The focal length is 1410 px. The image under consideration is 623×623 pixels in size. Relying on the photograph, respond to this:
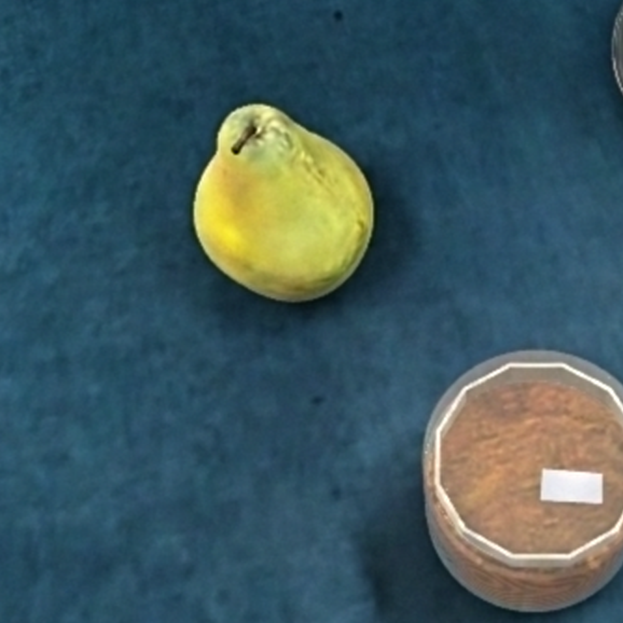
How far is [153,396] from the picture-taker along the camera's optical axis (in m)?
0.603

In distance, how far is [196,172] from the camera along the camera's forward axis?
25.57 inches

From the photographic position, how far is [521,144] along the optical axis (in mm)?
640

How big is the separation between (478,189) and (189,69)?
0.151m

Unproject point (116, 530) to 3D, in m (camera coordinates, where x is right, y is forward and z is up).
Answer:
(-0.078, 0.579, -0.088)

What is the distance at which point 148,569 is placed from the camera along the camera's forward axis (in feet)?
1.870

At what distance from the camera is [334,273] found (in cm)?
58.2

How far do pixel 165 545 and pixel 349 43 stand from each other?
25.5 cm

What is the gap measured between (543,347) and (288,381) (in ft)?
0.359

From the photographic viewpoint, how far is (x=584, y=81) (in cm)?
65.2

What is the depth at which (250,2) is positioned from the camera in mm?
689

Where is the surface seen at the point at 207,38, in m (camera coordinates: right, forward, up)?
(-0.049, 0.682, 0.131)

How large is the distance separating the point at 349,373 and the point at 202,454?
70 mm

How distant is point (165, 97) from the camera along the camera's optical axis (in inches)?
26.35
